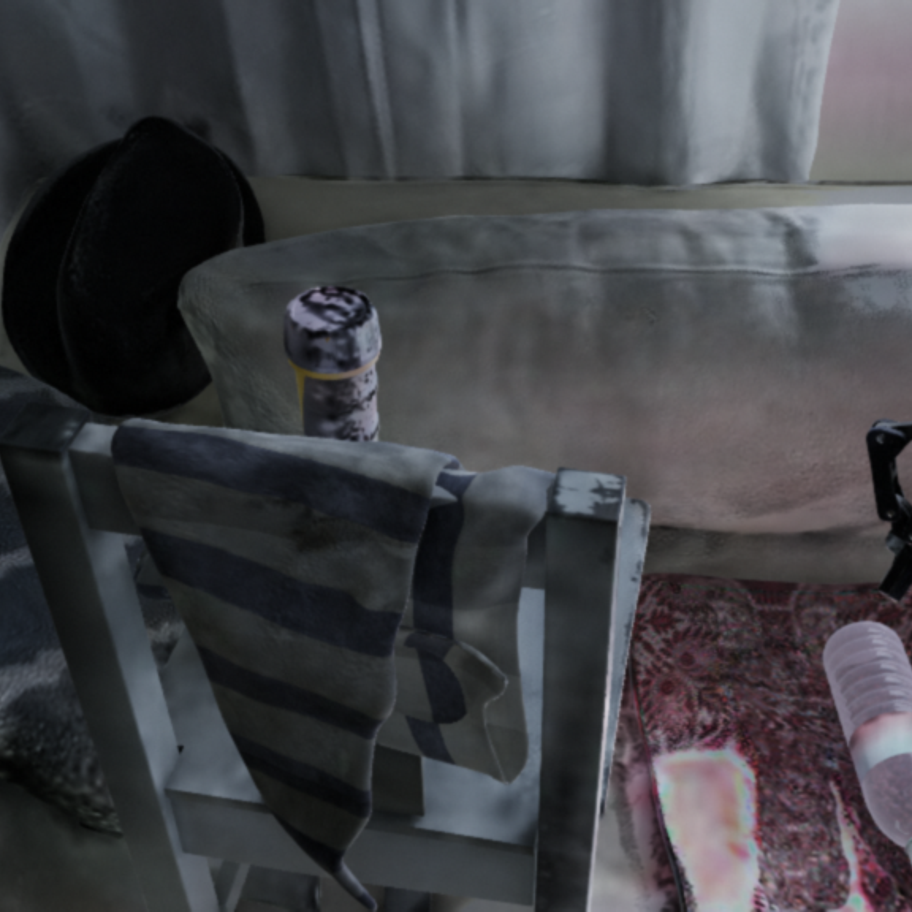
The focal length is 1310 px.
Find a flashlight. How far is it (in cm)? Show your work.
Position in the image: (350, 417)
Edges: (299, 403), (375, 396)
Apparent size = sqrt((375 - 299)**2 + (403 - 396)**2) = 76 px
Actual size ~ 4.2 cm
Distance = focal length * actual size / apparent size = 1310 * 4.2 / 76 = 72.4 cm
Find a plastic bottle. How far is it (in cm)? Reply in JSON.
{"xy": [906, 743], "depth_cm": 90.4}
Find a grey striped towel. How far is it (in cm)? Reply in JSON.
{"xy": [279, 545], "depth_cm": 53.5}
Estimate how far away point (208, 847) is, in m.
0.731
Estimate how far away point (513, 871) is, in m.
0.704
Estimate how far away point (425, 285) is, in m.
1.008
